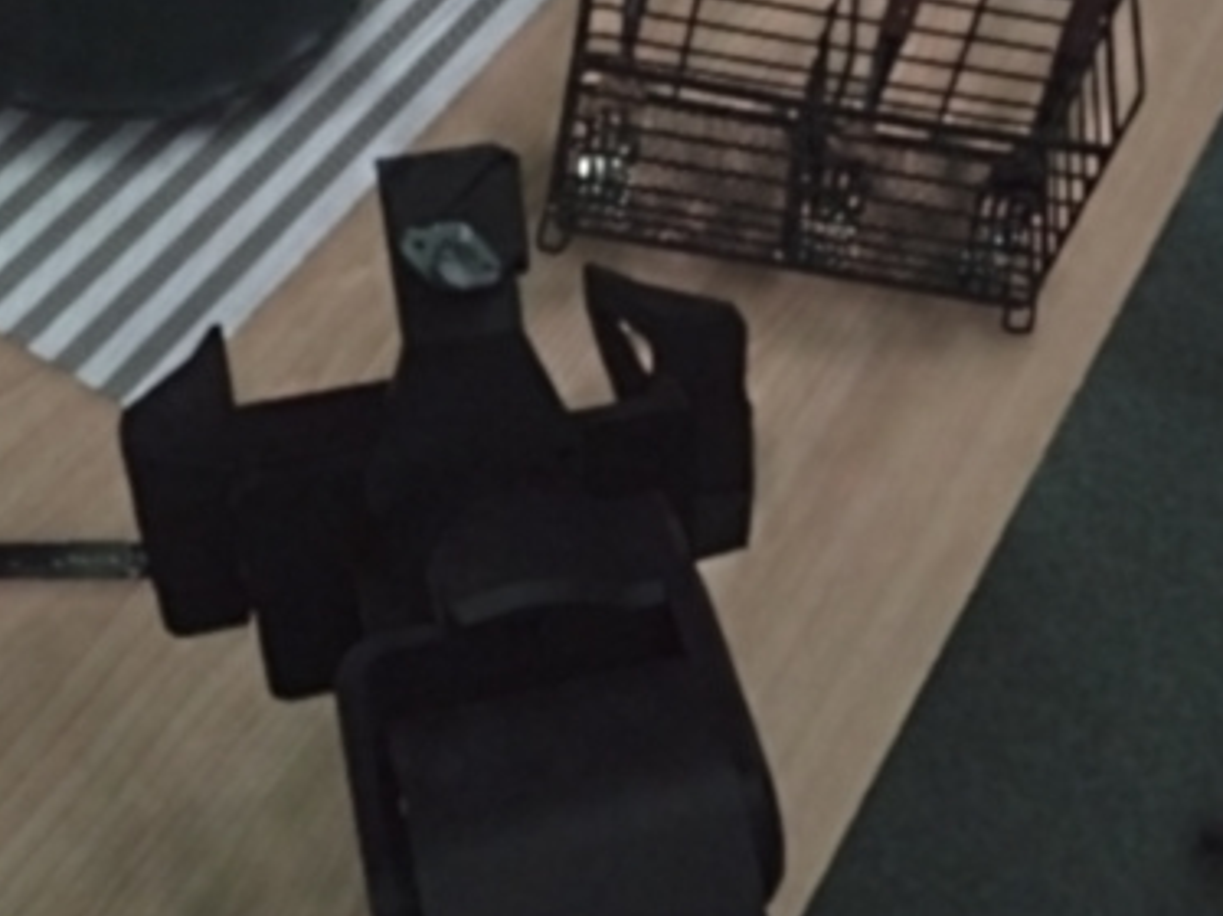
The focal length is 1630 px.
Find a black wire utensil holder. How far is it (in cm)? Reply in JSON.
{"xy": [815, 106], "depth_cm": 57.9}
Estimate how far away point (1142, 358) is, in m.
1.450
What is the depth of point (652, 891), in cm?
27.9
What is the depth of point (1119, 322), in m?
1.471
